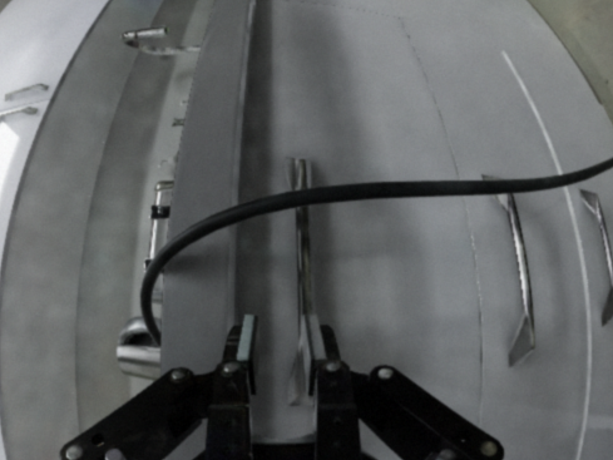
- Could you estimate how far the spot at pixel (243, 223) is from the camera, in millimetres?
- Close to 204mm.
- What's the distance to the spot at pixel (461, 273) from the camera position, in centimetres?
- The depth is 22.2cm.
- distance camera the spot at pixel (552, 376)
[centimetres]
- I'd say 20.7cm.
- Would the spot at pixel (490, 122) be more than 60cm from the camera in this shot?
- nope
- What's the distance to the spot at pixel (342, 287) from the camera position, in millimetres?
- That's 203mm.
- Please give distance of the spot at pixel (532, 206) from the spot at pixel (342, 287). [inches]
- 9.2in
